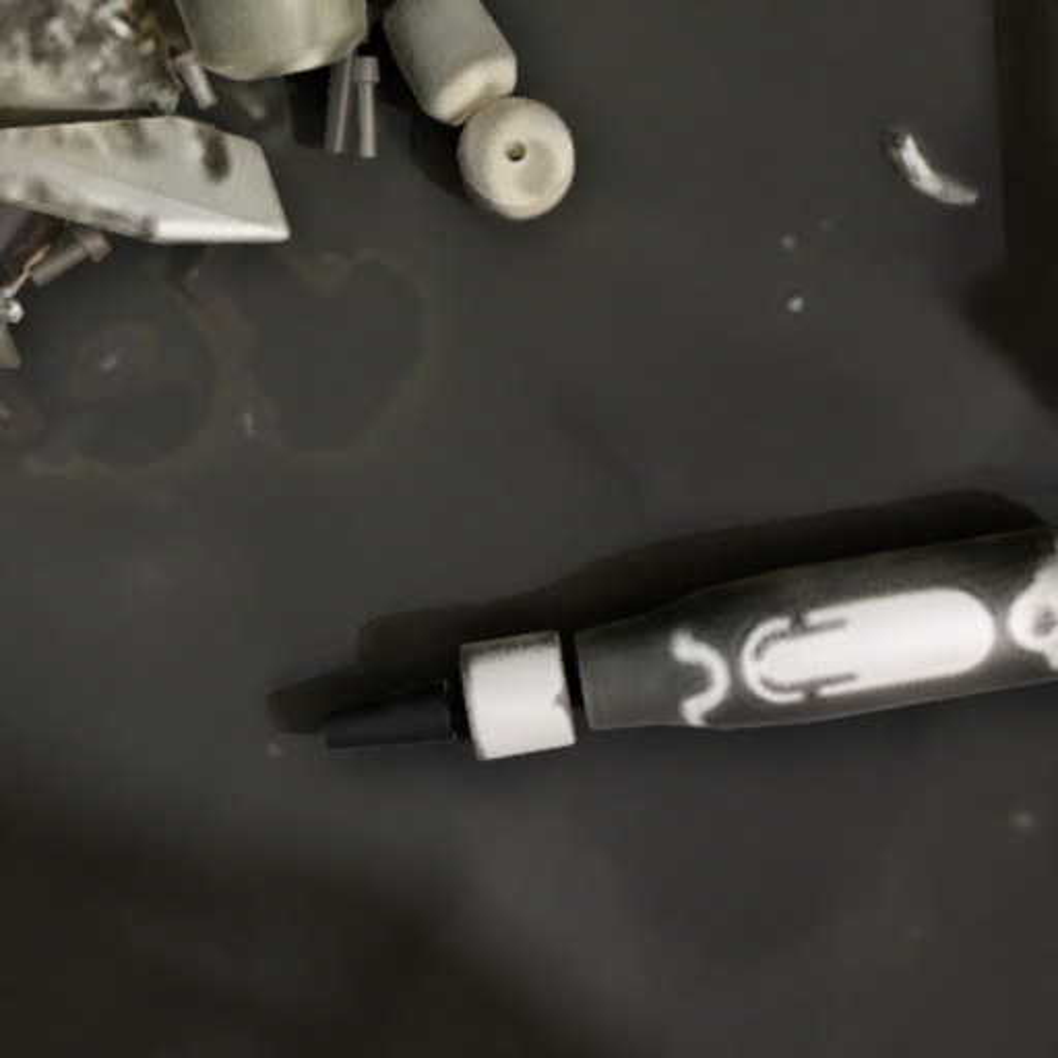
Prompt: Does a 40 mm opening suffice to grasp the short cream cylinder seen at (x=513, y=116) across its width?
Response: Yes

